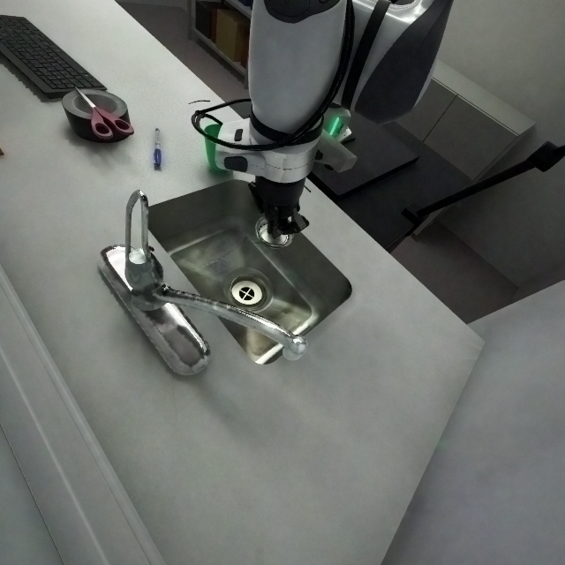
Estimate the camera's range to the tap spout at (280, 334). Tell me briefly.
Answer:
Maybe 0.291 meters.
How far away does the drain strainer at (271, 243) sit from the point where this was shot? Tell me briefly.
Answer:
Around 0.524 meters.
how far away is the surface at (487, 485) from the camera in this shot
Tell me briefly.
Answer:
Around 0.299 meters.
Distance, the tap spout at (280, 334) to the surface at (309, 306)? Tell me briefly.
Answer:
I'd say 0.357 meters.
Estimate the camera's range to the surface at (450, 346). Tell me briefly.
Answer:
Roughly 0.528 meters.
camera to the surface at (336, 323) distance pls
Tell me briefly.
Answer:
It's 0.486 meters away.
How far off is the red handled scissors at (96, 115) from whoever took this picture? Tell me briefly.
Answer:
Depth: 0.526 meters.
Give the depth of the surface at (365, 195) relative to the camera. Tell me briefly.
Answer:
Its depth is about 0.863 meters.
